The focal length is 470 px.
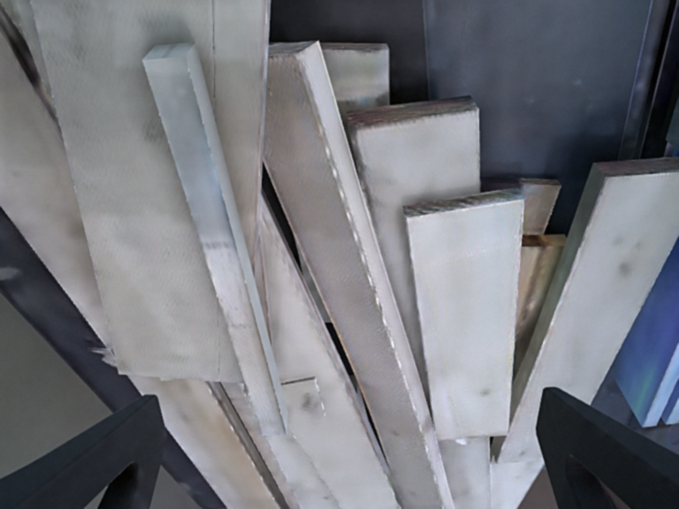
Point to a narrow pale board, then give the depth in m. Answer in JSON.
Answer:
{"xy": [347, 270], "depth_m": 0.283}

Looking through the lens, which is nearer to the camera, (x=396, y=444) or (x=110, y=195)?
(x=110, y=195)

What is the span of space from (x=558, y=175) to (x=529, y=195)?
23 mm

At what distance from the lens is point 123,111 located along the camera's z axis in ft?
0.611

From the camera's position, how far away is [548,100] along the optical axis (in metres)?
0.272

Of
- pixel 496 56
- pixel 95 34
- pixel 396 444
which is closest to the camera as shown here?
pixel 95 34

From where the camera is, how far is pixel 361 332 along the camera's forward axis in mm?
324

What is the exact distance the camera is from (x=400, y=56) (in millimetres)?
254

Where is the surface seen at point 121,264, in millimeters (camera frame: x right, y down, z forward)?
(-110, 5, 236)

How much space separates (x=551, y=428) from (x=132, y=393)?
1.401 ft

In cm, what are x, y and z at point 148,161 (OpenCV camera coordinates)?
(-8.1, -4.0, 20.0)

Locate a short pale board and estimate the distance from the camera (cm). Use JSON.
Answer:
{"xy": [486, 230], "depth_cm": 25.8}

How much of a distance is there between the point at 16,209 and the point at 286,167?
0.172 meters

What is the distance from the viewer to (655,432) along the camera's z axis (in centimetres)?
51.7

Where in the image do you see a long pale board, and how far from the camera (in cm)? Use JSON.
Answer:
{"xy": [346, 474], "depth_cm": 45.2}

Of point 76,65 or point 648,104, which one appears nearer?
point 76,65

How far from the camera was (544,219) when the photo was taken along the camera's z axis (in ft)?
1.040

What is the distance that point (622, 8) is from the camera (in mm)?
242

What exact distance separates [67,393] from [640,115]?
2.596 feet

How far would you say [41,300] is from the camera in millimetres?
362
